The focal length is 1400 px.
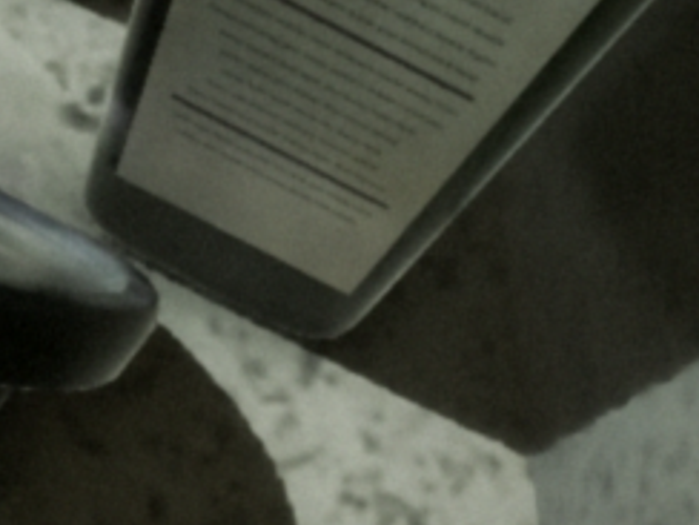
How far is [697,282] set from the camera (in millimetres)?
199

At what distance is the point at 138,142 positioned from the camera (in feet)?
0.667

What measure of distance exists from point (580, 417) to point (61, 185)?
9.7 cm

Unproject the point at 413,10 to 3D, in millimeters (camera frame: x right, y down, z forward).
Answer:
(7, -28, 154)

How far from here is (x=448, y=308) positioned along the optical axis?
0.256 m

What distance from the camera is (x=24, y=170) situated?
0.792ft

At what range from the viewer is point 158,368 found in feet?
0.773

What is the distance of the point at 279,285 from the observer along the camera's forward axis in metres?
0.227

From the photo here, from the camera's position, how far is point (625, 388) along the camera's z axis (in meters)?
0.218

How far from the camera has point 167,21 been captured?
174mm

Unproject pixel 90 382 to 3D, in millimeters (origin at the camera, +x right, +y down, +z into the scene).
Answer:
(-33, 15, 176)

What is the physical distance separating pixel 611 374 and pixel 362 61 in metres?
0.081

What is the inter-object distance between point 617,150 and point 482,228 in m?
0.046

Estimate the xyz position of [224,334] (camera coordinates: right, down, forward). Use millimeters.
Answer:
(-22, 12, 241)

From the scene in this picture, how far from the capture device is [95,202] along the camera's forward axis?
230 millimetres
